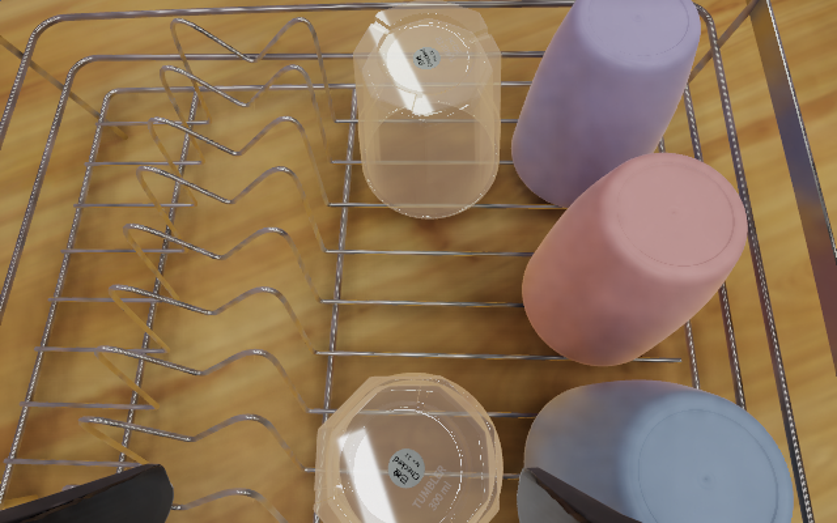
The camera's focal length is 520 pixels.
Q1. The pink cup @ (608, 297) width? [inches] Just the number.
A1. 2.5

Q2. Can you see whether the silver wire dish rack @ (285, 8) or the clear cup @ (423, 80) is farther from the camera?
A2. silver wire dish rack

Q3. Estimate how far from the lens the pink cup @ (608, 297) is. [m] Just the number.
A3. 0.203

